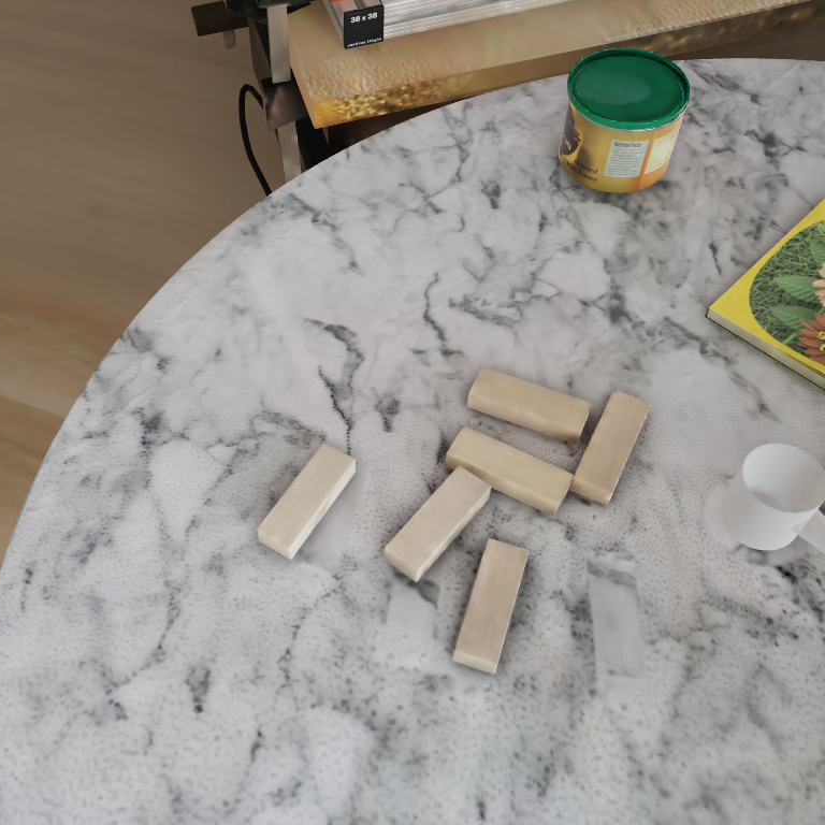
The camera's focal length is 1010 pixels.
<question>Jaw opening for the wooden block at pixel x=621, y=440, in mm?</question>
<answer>25</answer>
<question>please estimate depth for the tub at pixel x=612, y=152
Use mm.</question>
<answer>744</answer>
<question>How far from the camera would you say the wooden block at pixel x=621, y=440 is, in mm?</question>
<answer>634</answer>
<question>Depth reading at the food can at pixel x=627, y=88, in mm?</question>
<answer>743</answer>
